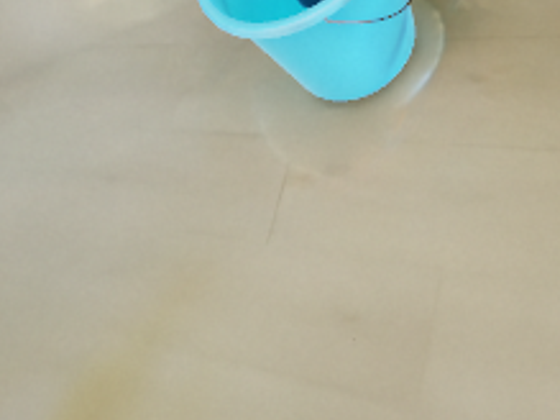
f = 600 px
The spot at pixel (318, 85) — depth?
Roughly 1.023 meters.
How far away does the spot at pixel (318, 78) sit from the point where this was shot?
Roughly 0.990 meters.
What distance separates the spot at pixel (369, 72) from the camera?
Roughly 0.986 meters.
delta depth the spot at pixel (361, 83) vs the spot at pixel (323, 34)?
Roughly 0.138 meters.
How far does the spot at pixel (267, 1) lie from the point of view of this shot?
Roughly 1.073 meters.
So how far away from us is the spot at pixel (382, 78) in this picture?
Roughly 1.013 meters.
Please estimate how far the spot at pixel (382, 78) lies from the spot at pixel (361, 83).
Roughly 0.039 meters.
